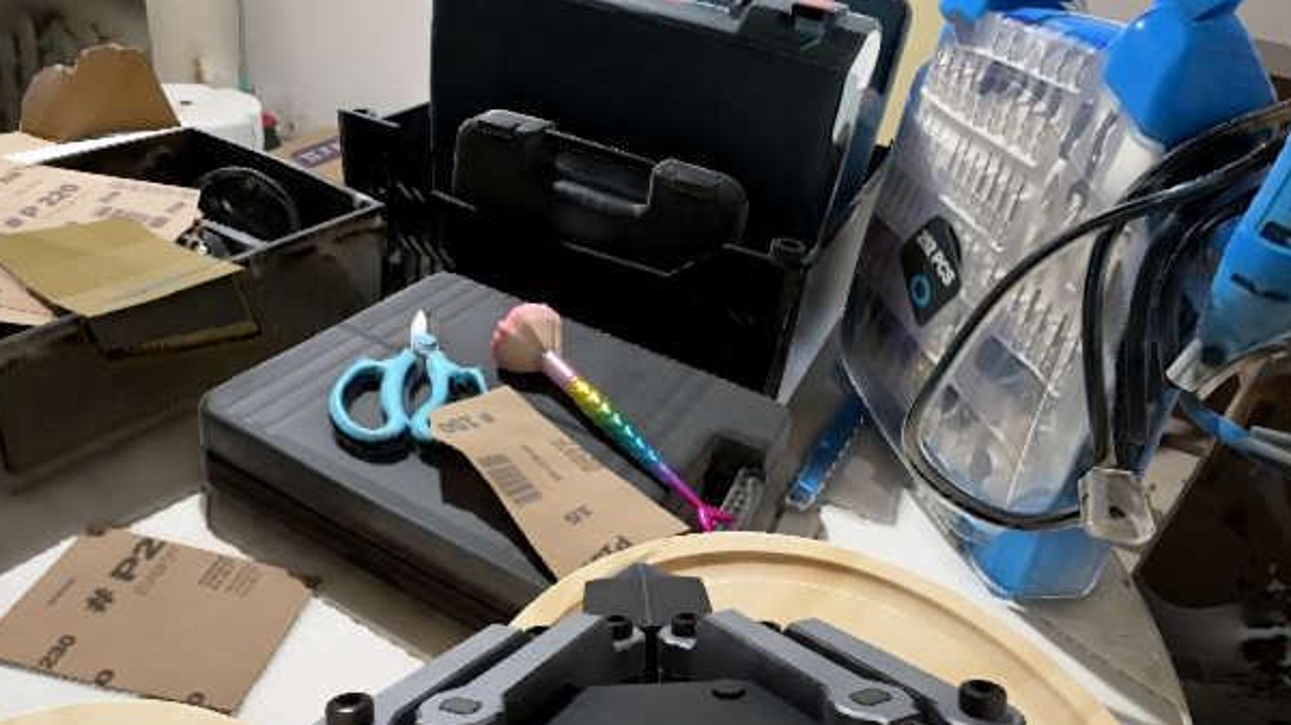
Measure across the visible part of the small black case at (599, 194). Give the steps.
Real span ~ 21.9 cm
Endpoints: (456, 151), (742, 238)
Apparent span = sqrt((742 - 456)**2 + (238 - 151)**2) = 299 px
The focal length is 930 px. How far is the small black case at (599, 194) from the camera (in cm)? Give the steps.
Distance from the camera = focal length * real span / apparent span = 930 * 21.9 / 299 = 68.1 cm
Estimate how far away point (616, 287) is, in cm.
65.0
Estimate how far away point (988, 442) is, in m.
0.542
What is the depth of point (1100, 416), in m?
0.436
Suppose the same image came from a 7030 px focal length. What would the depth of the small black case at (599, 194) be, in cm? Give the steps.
Distance from the camera = focal length * real span / apparent span = 7030 * 21.9 / 299 = 514.9 cm
